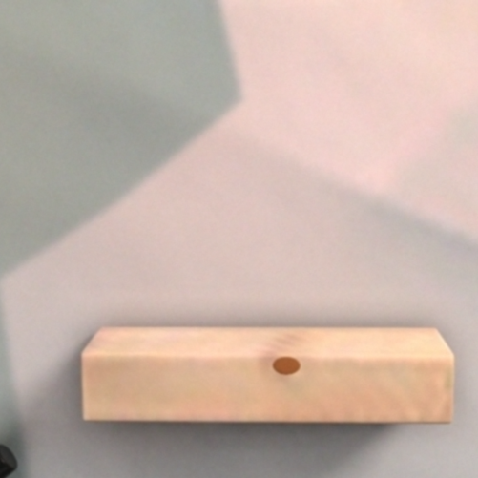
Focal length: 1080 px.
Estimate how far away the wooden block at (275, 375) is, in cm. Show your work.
True span ~ 7.5 cm
Edge pixels: (81, 375), (454, 375)
Span in the image = 454 - 81 = 373 px
Depth = focal length * true span / span in the image = 1080 * 7.5 / 373 = 21.7 cm
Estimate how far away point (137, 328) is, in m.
0.24
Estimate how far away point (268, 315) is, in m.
0.24
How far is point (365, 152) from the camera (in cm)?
23.4
